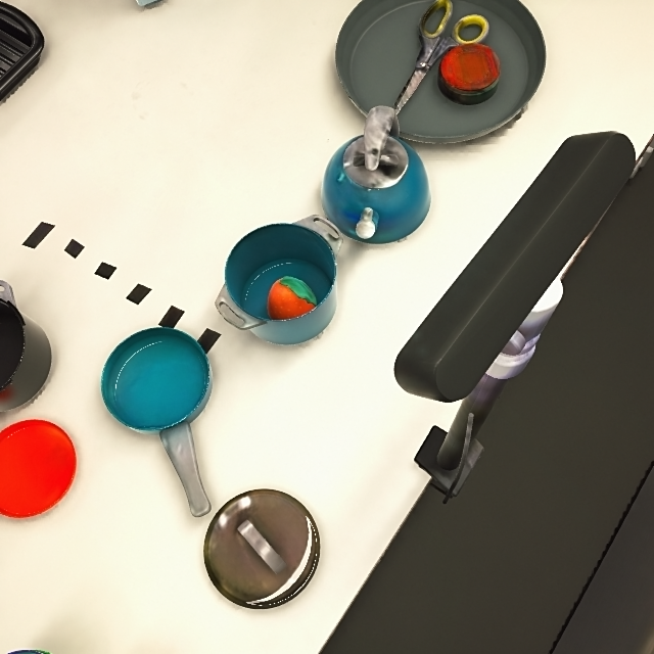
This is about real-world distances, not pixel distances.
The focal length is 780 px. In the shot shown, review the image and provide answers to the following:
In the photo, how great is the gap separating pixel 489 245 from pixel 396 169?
42.5 centimetres

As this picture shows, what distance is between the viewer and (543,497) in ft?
4.947

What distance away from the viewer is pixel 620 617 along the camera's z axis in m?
1.068

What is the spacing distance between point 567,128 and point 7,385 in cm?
68.2

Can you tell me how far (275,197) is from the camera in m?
0.907

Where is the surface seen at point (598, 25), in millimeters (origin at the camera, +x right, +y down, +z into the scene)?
(340, -378, 975)

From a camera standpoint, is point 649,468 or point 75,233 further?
point 649,468

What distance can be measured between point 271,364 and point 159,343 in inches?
4.87

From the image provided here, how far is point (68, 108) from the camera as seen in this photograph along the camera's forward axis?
973mm

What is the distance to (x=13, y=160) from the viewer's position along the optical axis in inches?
37.33

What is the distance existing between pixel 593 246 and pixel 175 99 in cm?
107.2

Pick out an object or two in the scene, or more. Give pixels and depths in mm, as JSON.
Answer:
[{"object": "teal kettle", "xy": [414, 198], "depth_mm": 838}, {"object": "teal shallow pan", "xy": [157, 361], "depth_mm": 834}, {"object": "teal pot", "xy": [253, 272], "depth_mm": 862}, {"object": "scissors", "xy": [448, 45], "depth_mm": 960}, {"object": "pot lid", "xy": [275, 528], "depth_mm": 753}]

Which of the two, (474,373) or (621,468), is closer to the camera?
(474,373)

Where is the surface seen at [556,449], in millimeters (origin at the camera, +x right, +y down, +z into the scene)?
(455, 242, 1542)

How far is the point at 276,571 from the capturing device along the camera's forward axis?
0.735 meters

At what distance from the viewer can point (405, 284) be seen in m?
0.855

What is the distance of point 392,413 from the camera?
800 mm
